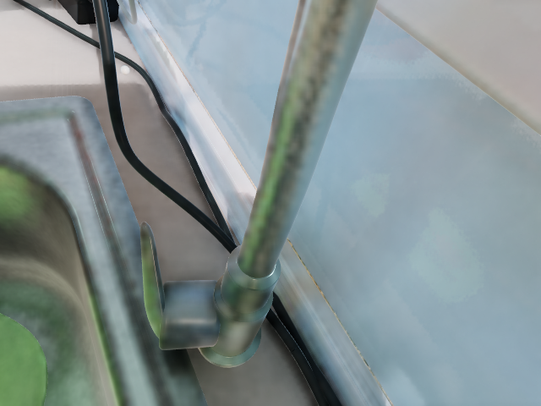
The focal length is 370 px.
Need to know if pixel (336, 374) is further from the camera than pixel (503, 282). Write 1 for yes and 0 for no. Answer: 1
Need to know if pixel (78, 200) is further from the camera than pixel (169, 130). Write 1 for yes and 0 for no. Answer: 0
Need to know if pixel (529, 400) is further from the camera than pixel (424, 5). Write 1 for yes and 0 for no. Answer: 1
quick q: pixel (232, 260) under 0.076 m from the cam? Write 1 for yes and 0 for no. Answer: 0
How far is pixel (503, 282) to pixel (78, 200)? [metres] Answer: distance from pixel (503, 282) to pixel (78, 200) is roughly 0.289 m
What's the 3D distance pixel (336, 374) to pixel (169, 130)? [metres] Answer: Pixel (169, 130) lies at a distance from pixel (336, 374) of about 0.267 m.
